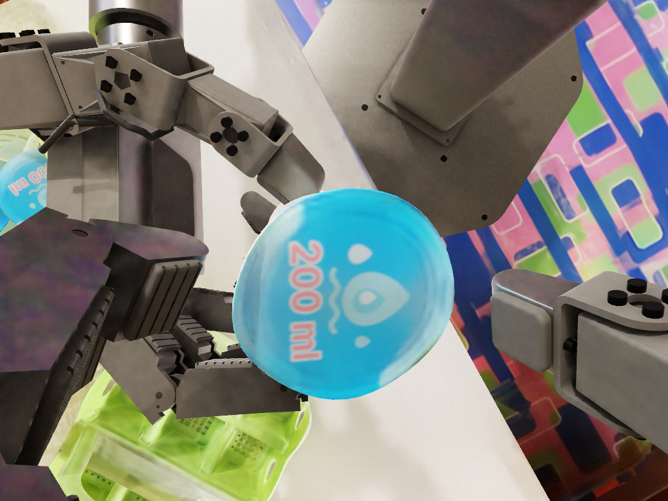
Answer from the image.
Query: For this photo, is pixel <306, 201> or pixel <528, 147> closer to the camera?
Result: Pixel <306, 201>
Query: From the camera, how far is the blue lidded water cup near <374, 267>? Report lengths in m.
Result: Roughly 0.131 m
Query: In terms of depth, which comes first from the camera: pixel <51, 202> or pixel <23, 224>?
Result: Pixel <23, 224>
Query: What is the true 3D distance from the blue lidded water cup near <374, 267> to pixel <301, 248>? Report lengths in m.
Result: Roughly 0.024 m
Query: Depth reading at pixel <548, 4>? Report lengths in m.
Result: Roughly 0.385 m
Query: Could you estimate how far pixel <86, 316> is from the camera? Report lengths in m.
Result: Roughly 0.068 m
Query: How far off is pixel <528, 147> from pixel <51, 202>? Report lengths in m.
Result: Roughly 0.857 m
